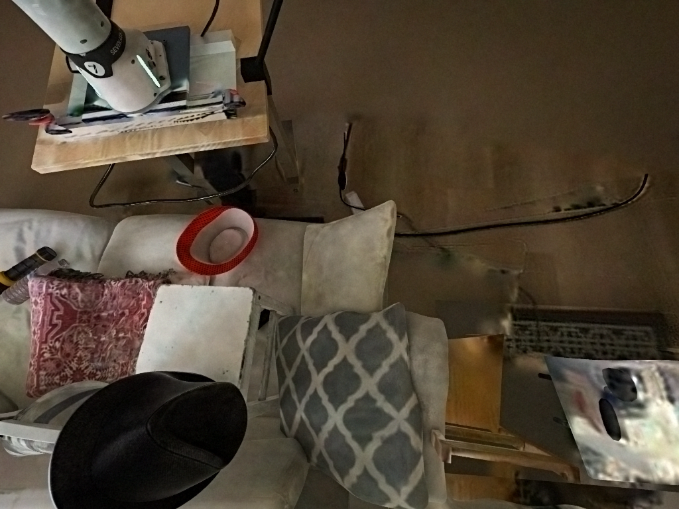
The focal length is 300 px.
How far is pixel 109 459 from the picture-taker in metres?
0.374

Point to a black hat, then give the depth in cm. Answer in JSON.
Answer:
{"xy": [94, 463], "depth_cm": 37.6}

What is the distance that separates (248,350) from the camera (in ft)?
2.245

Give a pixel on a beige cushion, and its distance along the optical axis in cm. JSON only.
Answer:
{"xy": [350, 258], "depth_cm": 75.6}

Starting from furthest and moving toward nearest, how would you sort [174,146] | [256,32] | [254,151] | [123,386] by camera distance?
[254,151] > [256,32] > [174,146] > [123,386]

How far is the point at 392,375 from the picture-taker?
0.636 metres

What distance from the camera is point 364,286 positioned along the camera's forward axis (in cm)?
72.6

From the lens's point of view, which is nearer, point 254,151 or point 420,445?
point 420,445

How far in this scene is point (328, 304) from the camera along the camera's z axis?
0.755 metres

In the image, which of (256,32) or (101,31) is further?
(256,32)

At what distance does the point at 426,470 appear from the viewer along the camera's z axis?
62.6 cm

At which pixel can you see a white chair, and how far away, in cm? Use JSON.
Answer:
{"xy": [217, 321], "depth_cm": 68.4}

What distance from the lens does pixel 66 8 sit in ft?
1.734

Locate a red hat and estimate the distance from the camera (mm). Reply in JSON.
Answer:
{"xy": [195, 253], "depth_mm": 939}

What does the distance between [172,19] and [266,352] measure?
1.008 m

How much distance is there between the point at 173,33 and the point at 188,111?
0.285 meters

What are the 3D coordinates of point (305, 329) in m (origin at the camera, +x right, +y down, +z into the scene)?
(-0.086, 0.188, 0.742)

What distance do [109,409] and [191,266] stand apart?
50.3 cm

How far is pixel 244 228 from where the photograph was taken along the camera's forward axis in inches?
40.22

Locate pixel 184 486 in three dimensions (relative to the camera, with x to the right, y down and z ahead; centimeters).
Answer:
(-23.0, 34.6, 43.9)

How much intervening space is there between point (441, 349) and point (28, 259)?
135.8cm
